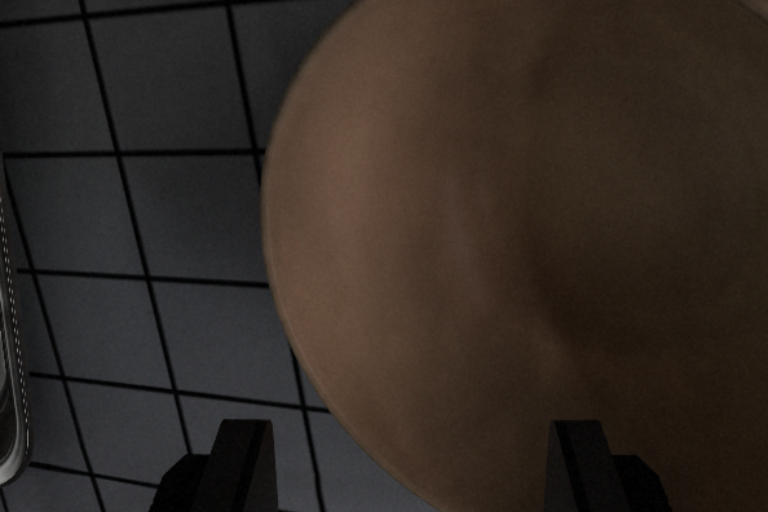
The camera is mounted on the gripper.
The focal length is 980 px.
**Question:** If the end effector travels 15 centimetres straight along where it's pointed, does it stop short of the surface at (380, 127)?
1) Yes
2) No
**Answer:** 2

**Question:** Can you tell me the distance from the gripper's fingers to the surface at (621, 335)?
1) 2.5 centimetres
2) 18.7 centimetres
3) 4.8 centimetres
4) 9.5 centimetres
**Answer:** 4

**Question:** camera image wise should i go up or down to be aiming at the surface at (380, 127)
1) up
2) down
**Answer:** 1

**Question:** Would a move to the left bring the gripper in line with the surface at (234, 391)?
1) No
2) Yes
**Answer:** 2

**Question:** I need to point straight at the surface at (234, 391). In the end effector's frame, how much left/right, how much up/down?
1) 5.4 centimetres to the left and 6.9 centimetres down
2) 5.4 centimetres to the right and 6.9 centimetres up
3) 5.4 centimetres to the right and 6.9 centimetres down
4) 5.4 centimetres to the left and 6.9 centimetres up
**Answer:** 1

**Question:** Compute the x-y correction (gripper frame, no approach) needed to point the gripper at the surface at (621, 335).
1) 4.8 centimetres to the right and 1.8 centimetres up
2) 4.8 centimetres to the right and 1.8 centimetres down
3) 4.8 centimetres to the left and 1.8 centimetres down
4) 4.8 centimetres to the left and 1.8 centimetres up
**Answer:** 2

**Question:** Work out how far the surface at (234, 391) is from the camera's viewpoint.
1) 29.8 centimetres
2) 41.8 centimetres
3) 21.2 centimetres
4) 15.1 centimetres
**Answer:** 1

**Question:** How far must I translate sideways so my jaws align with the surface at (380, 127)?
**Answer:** 0.7 centimetres to the left

